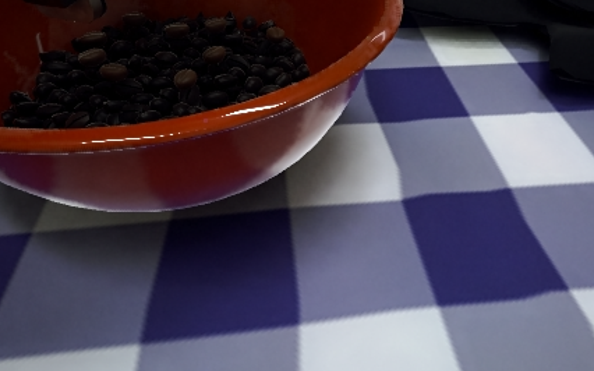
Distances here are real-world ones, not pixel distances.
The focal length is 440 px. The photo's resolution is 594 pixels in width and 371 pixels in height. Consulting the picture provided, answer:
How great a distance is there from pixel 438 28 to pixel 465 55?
3.2 cm

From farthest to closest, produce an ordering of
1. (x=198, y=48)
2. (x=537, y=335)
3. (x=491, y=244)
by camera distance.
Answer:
1. (x=198, y=48)
2. (x=491, y=244)
3. (x=537, y=335)

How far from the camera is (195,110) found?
0.159 meters

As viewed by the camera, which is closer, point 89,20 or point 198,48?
point 89,20

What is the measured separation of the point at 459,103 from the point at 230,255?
0.403ft

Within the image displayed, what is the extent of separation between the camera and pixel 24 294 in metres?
0.133

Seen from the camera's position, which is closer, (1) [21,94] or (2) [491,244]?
(2) [491,244]

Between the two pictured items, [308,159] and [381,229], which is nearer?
[381,229]

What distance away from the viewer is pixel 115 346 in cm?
12.0

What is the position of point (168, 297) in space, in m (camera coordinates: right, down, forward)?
(-0.036, 0.032, 0.130)

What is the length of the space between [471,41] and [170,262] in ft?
0.640

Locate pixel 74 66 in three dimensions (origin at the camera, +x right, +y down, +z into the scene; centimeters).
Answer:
(-8.9, -4.8, 18.8)

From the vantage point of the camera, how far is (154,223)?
5.91 inches

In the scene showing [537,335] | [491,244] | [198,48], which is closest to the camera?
[537,335]

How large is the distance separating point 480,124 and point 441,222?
61 mm

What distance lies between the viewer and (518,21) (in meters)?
0.225

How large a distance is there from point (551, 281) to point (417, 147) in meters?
0.070

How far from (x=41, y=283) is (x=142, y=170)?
0.186 feet

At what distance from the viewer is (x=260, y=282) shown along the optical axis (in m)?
0.132

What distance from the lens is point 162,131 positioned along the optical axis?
0.303 ft

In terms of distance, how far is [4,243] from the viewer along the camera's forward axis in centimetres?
14.7

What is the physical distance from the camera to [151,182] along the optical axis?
11.2 cm

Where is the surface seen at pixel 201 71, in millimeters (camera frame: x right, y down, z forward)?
(-39, -47, 186)
